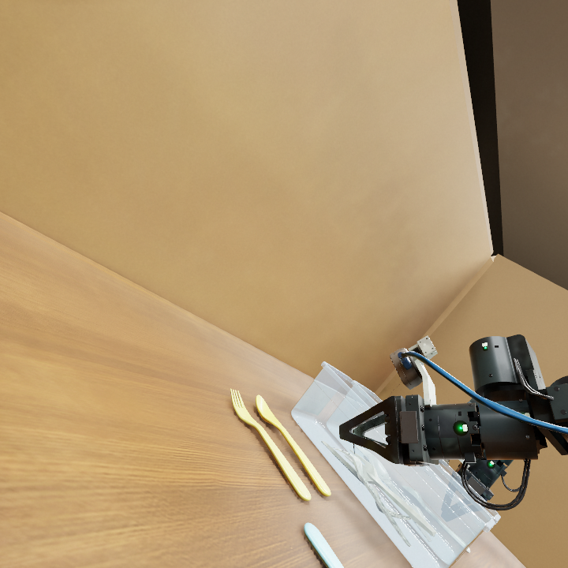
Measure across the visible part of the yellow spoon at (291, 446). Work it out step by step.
Real size ≈ 15.4 cm
Edges: (255, 399), (328, 496)
Size in pixels = √((328 − 255)² + (496 − 399)²) = 121 px
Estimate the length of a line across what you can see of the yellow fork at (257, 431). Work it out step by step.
Real size ≈ 15.1 cm
Edges: (231, 393), (306, 500)
Size in pixels = √((306 − 231)² + (500 − 393)²) = 131 px
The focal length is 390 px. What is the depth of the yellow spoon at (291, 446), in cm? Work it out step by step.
Distance = focal length × real size ÷ size in pixels = 390 × 15.4 ÷ 121 = 49.6 cm
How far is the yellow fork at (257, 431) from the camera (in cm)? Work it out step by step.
Distance = focal length × real size ÷ size in pixels = 390 × 15.1 ÷ 131 = 45.0 cm
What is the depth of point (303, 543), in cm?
33.2
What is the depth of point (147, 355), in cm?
41.5
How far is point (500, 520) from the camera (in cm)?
113.7
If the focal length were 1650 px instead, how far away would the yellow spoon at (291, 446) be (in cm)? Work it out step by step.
Distance = focal length × real size ÷ size in pixels = 1650 × 15.4 ÷ 121 = 210.0 cm
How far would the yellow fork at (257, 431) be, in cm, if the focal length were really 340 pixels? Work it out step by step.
Distance = focal length × real size ÷ size in pixels = 340 × 15.1 ÷ 131 = 39.2 cm
